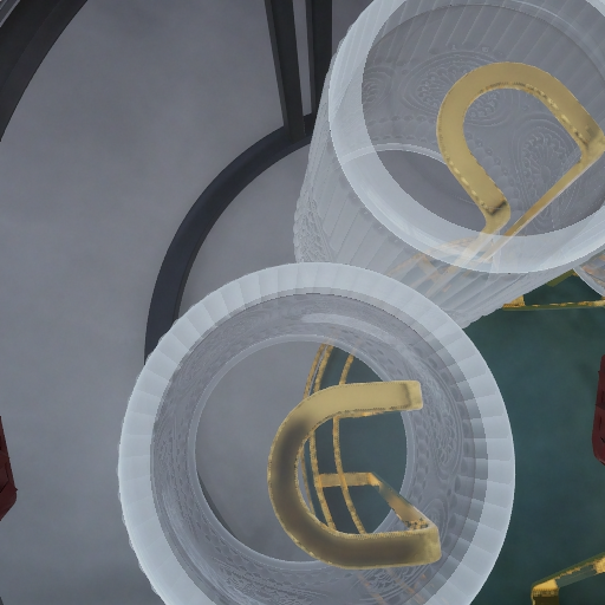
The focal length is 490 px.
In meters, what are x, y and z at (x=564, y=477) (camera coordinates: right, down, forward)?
(0.123, 0.083, 0.233)

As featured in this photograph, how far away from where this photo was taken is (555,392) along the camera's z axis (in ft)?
0.798

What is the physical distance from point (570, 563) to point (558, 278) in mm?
129

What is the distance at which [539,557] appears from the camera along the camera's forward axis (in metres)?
0.225

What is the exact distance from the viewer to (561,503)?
0.230 m

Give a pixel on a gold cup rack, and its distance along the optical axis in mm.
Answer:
[540,592], 192 mm

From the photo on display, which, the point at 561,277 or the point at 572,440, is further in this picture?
the point at 572,440

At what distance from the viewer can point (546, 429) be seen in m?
0.239

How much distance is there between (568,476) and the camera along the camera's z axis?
0.233 metres

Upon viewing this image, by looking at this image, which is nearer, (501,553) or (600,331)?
(501,553)

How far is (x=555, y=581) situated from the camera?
17.9cm

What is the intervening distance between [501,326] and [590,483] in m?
0.082

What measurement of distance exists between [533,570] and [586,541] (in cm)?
2.8

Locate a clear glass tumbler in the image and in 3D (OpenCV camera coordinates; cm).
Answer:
[369, 453], at (1.1, 2.5, 8.2)

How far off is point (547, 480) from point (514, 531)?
2.8cm

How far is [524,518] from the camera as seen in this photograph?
0.230m

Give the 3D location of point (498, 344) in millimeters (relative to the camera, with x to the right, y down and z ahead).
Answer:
(99, 21, 251)

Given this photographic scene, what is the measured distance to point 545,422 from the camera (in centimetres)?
24.0
